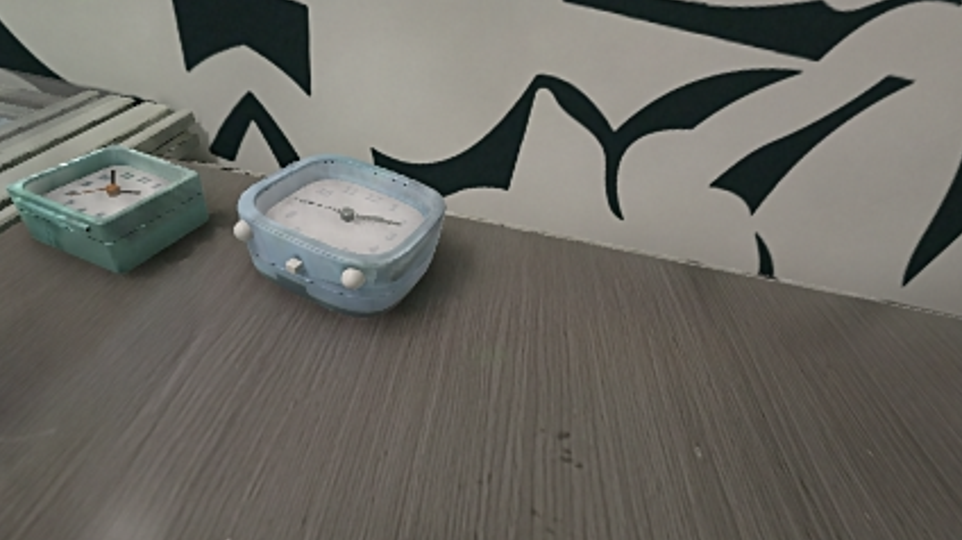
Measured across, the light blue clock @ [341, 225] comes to 97 mm.
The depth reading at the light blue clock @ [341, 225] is 213 mm.
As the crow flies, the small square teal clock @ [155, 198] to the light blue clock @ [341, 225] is 96 mm.
